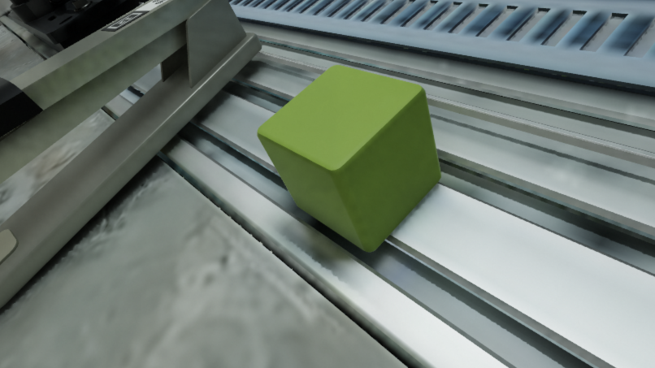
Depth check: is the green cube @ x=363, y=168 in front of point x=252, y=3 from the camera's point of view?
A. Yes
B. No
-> A
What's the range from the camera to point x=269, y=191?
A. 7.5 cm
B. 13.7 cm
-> B
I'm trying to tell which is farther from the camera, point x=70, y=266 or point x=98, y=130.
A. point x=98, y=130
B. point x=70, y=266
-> A
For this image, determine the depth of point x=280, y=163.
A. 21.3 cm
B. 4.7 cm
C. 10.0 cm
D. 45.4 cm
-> C
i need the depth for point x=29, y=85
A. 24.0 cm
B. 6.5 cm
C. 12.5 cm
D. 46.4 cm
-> C
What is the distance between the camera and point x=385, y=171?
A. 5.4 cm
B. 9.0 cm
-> B
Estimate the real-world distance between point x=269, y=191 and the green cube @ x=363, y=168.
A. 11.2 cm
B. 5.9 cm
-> B
